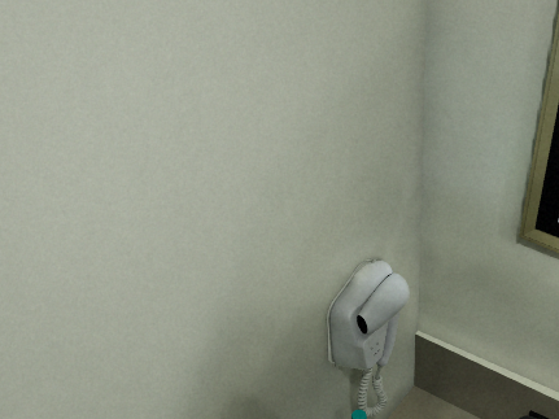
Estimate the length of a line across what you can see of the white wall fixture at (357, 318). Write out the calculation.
Physical span ≈ 20.8 cm
Endpoints: (353, 368), (363, 264)
Span in the image = √((363 − 353)² + (368 − 264)²) = 104 px
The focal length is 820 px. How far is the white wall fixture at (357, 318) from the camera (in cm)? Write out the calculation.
Distance = focal length × physical span / span in the image = 820 × 20.8 / 104 = 164.0 cm
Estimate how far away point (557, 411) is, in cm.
183.2
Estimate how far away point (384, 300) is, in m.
1.58
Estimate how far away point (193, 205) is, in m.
1.12
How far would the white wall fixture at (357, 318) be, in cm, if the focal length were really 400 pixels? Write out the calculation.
Distance = focal length × physical span / span in the image = 400 × 20.8 / 104 = 80.0 cm
